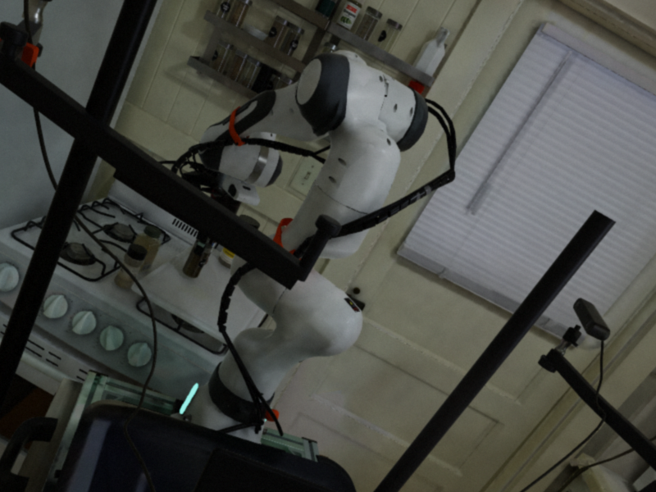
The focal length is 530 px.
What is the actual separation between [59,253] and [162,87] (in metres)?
1.177

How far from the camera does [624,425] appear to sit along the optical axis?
1.011 meters

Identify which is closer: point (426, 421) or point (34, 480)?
point (34, 480)

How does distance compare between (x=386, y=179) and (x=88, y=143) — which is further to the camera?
(x=386, y=179)

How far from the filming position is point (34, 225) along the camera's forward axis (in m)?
1.261

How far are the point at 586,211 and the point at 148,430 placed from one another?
143.8 centimetres

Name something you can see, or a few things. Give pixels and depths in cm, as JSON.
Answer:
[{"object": "burner grate", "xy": [166, 234], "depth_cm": 155.5}]

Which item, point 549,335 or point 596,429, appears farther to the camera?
point 549,335

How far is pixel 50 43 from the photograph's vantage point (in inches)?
42.83

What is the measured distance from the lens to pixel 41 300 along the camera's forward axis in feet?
1.836

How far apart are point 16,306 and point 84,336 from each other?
630 millimetres

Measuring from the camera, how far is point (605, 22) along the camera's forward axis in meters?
1.504

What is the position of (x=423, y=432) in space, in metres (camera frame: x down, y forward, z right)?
(0.267, 0.759, 0.136)

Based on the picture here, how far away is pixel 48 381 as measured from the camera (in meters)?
1.165

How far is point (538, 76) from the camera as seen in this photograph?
5.148 ft

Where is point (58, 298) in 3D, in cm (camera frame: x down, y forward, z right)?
(11.3, 111.6, -58.5)

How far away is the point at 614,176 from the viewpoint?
1631mm

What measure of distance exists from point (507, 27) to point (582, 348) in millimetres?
1053
